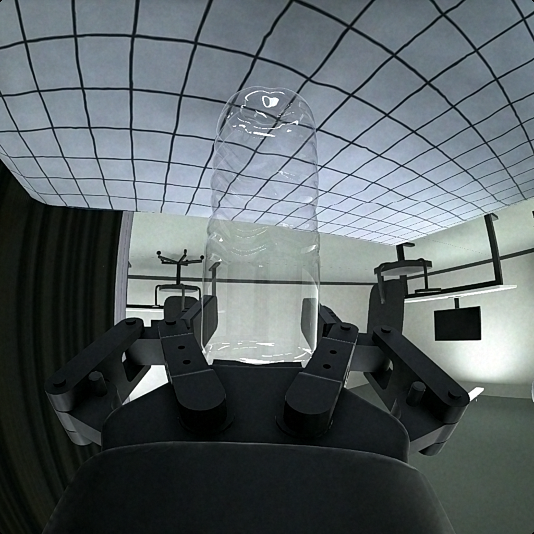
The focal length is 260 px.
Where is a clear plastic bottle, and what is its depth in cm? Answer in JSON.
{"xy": [272, 155], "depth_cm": 11.4}
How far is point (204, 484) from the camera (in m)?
0.02
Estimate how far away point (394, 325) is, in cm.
179.4
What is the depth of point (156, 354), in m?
0.10
